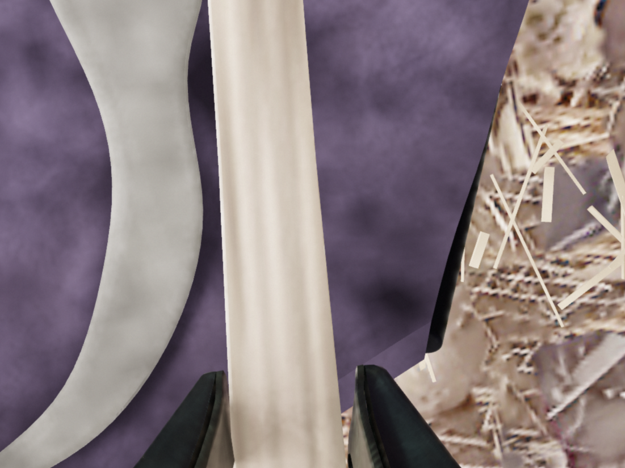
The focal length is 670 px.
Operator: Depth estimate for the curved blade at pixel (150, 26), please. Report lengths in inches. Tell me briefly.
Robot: I'd say 7.5 in.
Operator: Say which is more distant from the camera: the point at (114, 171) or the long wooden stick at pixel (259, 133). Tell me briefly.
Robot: The point at (114, 171) is further away.
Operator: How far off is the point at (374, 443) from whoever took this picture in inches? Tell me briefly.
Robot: About 2.9 in.
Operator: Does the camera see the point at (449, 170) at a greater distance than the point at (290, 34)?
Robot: yes
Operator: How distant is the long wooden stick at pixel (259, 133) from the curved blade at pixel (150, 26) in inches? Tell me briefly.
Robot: ~5.0 in
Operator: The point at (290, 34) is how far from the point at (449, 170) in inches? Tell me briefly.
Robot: It's about 5.4 in.
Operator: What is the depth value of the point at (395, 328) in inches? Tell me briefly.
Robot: 7.8 in or so.
